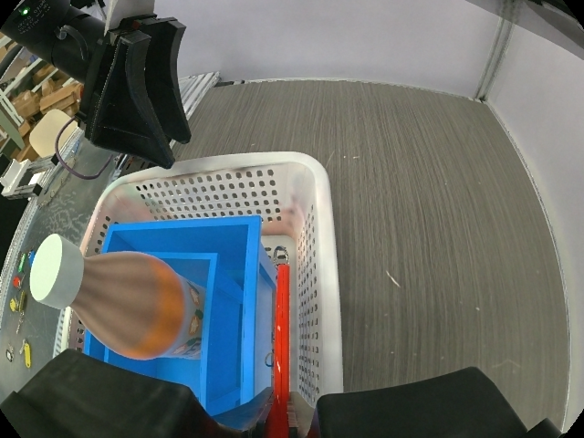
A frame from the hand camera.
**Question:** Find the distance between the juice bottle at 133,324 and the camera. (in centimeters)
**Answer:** Roughly 10.7 cm.

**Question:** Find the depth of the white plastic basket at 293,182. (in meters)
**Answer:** Roughly 0.229 m.

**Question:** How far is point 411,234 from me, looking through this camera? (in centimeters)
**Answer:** Roughly 27.5 cm.

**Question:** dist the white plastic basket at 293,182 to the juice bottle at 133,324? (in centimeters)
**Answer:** Roughly 17.9 cm.

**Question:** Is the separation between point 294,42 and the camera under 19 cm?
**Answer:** Nope.

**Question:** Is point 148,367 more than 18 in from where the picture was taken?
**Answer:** Nope.

